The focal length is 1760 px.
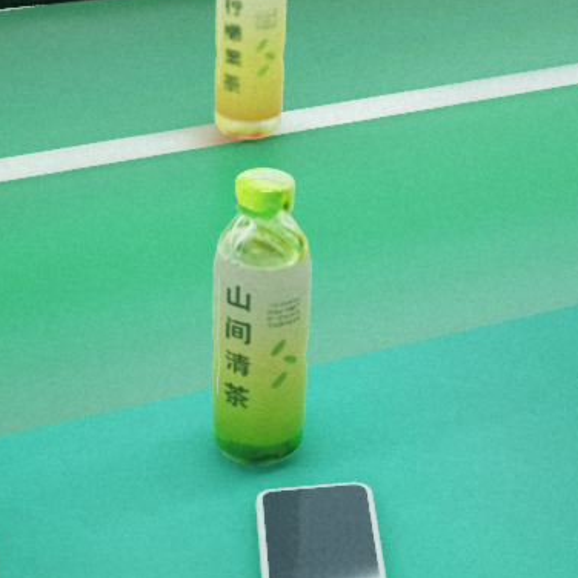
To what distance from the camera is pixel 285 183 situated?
3.659 ft

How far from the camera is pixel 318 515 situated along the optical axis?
1.13m

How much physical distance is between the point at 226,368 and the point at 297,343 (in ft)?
0.17

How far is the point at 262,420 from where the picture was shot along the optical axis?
1170 mm

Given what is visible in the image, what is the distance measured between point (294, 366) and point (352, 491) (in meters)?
0.09

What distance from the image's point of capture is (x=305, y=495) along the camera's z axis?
1151 millimetres

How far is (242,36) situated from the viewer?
160.6 cm

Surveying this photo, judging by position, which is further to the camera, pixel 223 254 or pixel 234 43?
pixel 234 43

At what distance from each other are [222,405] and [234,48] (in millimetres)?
529

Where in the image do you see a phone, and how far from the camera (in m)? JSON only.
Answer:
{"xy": [323, 568], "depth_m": 1.086}

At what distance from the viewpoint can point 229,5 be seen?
1597mm

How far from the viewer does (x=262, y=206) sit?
1108 millimetres

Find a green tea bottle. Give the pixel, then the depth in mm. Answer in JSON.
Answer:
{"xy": [243, 295], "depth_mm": 1126}

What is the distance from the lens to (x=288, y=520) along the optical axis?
1.13 metres

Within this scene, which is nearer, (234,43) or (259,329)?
(259,329)

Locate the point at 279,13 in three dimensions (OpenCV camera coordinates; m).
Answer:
(-0.009, -0.252, 1.607)

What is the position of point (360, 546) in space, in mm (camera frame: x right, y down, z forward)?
(45, 162, 1106)

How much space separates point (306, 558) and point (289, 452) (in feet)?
0.38
